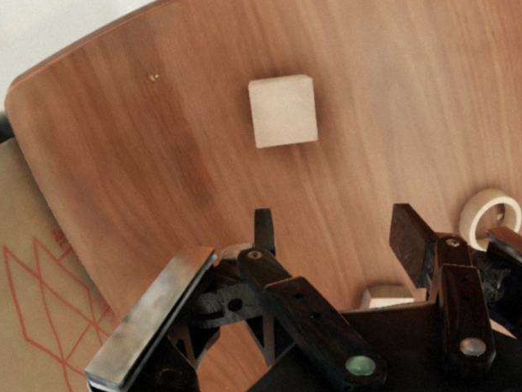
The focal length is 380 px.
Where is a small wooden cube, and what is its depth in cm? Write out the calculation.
Pixel: (288, 108)
Edge pixels: (251, 114), (314, 106)
Span in pixels = √((314 − 251)² + (114 − 106)²) = 64 px
Real span ≈ 2.8 cm
Depth = focal length × real span / span in pixels = 380 × 2.8 / 64 = 16.6 cm
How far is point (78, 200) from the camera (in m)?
0.204
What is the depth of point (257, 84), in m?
0.164
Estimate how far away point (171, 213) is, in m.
0.210
